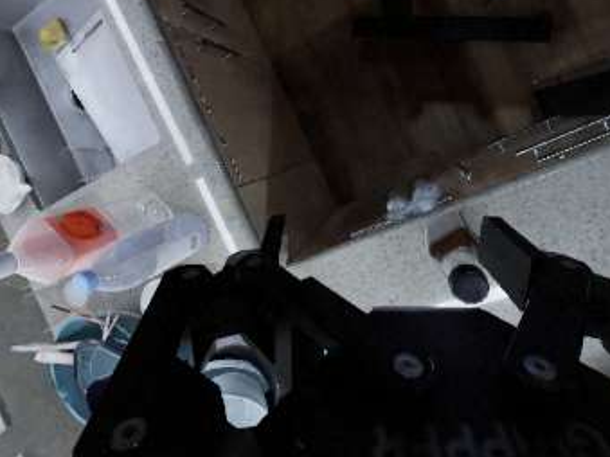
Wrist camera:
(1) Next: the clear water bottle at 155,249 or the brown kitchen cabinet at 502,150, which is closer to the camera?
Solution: The clear water bottle
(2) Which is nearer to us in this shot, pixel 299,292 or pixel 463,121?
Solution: Pixel 299,292
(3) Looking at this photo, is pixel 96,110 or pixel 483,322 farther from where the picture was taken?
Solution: Pixel 96,110
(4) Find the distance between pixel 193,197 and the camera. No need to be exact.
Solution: Approximately 0.71 metres
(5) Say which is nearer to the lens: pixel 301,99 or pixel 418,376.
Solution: Pixel 418,376
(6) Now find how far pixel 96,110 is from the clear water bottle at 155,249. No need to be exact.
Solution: Approximately 0.56 metres
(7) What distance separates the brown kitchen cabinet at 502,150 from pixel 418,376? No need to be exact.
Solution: Approximately 1.07 metres
